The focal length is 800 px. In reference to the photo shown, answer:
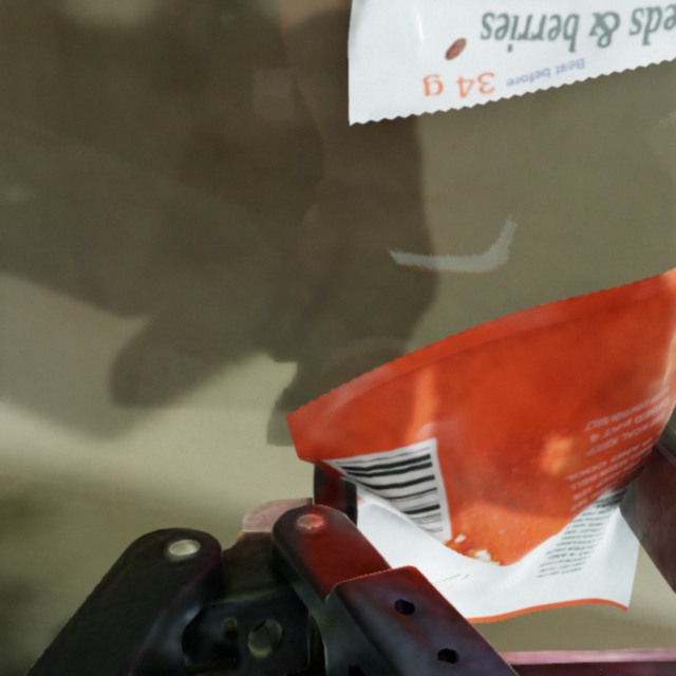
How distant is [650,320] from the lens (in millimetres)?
122

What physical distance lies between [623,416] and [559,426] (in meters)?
0.011

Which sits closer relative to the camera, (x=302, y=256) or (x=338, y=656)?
(x=338, y=656)

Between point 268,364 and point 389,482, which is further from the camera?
point 268,364

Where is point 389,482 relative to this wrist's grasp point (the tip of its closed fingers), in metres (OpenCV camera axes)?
(-0.022, -0.002, -0.039)

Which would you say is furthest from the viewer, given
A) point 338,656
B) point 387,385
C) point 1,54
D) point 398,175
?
point 398,175

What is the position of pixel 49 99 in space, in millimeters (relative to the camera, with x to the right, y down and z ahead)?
(-58, -48, 161)

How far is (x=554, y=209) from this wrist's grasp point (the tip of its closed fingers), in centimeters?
6.2

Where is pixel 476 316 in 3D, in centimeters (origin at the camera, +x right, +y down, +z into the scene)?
(3.7, -0.6, 21.0)

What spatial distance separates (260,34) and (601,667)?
124 mm

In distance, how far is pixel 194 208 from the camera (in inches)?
7.14

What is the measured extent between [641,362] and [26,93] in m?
0.127

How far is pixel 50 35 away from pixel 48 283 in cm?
6.3

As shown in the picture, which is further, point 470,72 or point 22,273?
point 22,273

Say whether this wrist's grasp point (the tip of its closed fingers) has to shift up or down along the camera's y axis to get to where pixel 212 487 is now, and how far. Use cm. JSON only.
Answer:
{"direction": "down", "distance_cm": 2.3}

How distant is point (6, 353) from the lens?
20.9 cm

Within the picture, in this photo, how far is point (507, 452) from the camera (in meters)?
0.133

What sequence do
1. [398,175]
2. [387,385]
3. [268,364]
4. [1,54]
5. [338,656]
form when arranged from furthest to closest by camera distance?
1. [268,364]
2. [398,175]
3. [1,54]
4. [387,385]
5. [338,656]

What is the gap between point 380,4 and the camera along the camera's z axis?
0.392 feet

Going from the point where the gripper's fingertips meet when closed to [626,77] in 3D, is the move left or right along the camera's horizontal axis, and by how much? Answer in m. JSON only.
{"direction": "right", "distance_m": 0.030}

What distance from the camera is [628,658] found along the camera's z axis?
9.3 cm

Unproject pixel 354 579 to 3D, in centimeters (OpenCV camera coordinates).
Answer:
(0.2, 2.9, 9.5)

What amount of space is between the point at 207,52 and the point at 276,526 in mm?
94

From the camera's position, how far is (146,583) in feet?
0.340

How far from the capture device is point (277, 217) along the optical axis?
184mm

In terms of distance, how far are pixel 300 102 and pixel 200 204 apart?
3.4 cm

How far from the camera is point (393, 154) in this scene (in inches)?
6.88
